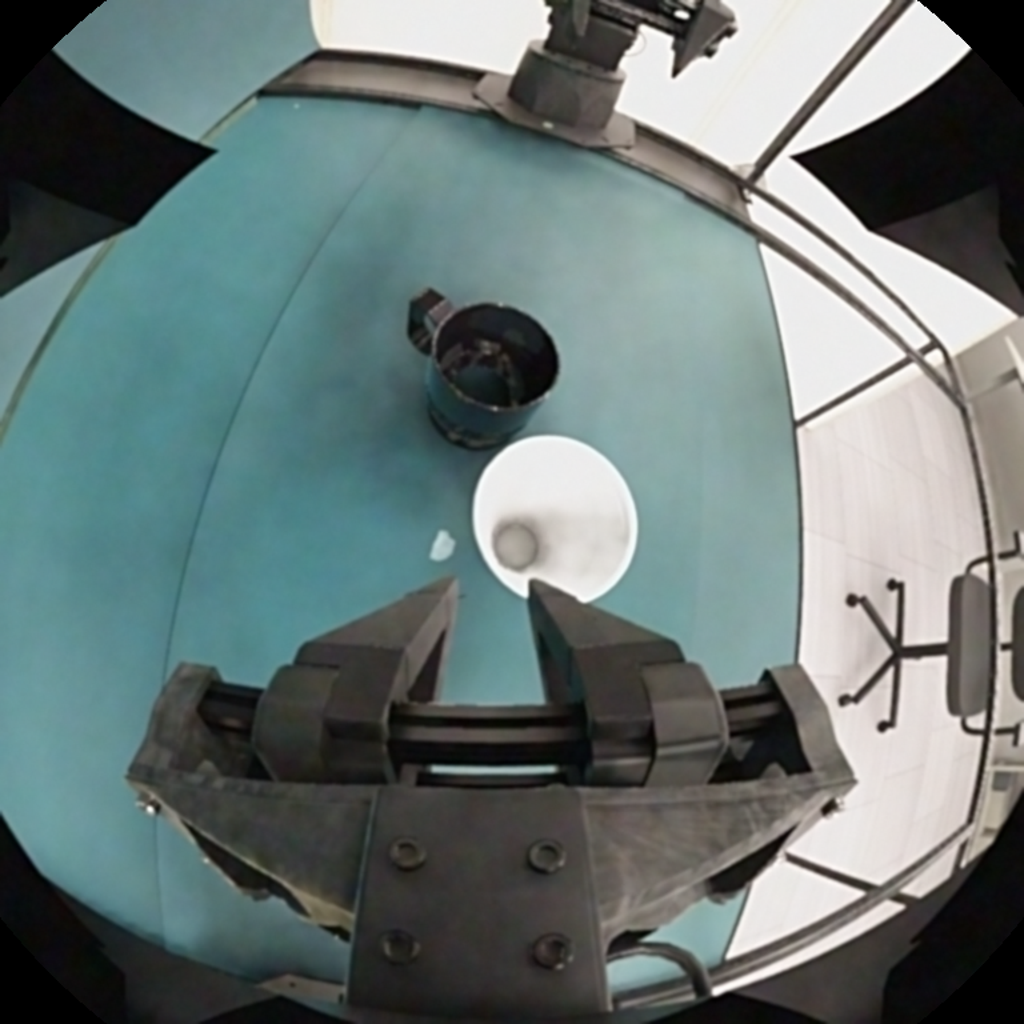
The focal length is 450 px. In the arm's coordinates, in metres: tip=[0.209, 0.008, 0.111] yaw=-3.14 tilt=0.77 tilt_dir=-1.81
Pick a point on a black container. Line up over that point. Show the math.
Black container: at (516, 360)
Spot straight below the gripper: (454, 595)
Gap right in the picture ≈ 0.032 m
Gap up in the picture ≈ 0.149 m
Picture right, in the arm's axes = (cos(yaw), sin(yaw)) = (cos(-3.14), sin(-3.14)) = (-1.000, -0.002)
Picture up, in the arm's axes = (-sin(yaw), cos(yaw)) = (0.002, -1.000)
Move = gap right × picture right + gap up × picture up = 0.032 × (-1.000, -0.002) + 0.149 × (0.002, -1.000) = (-0.032, -0.149) m
Goal = tip + move = (0.209, 0.008) + (-0.032, -0.149) = (0.177, -0.141) m
Length of the move = √((-0.032)² + (-0.149)²) = 0.152 m
Already lined up (within 0.02 m)? 0.152 ≥ 0.02, so no
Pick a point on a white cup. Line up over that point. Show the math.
White cup: at (538, 492)
Spot straight below the gripper: (454, 595)
Gap right in the picture ≈ 0.043 m
Gap up in the picture ≈ 0.058 m
Picture right, in the arm's axes = (cos(yaw), sin(yaw)) = (cos(-3.14), sin(-3.14)) = (-1.000, -0.002)
Picture up, in the arm's axes = (-sin(yaw), cos(yaw)) = (0.002, -1.000)
Move = gap right × picture right + gap up × picture up = 0.043 × (-1.000, -0.002) + 0.058 × (0.002, -1.000) = (-0.043, -0.058) m
Goal = tip + move = (0.209, 0.008) + (-0.043, -0.058) = (0.166, -0.050) m
Length of the move = √((-0.043)² + (-0.058)²) = 0.072 m
Already lined up (within 0.02 m)? 0.072 ≥ 0.02, so no
